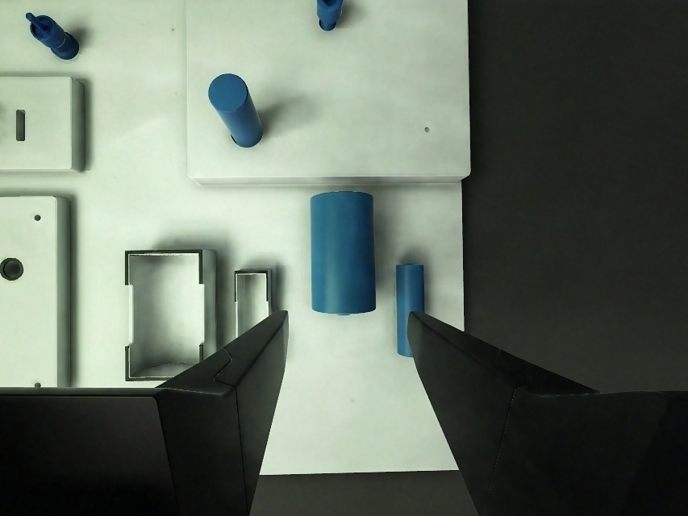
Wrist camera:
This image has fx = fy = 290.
**Question:** Determine whether the large blue cylinder near (334, 273) or pixel (602, 448) is closer to the camera. Tell me briefly.
**Answer:** Pixel (602, 448) is in front.

**Question:** how far past pixel (128, 203) is pixel (621, 185), depth-wise
Tell me briefly.
**Answer:** Roughly 1.5 inches.

**Question:** Let me know the depth of pixel (177, 340). Tell me briefly.
**Answer:** The depth is 6.2 inches.

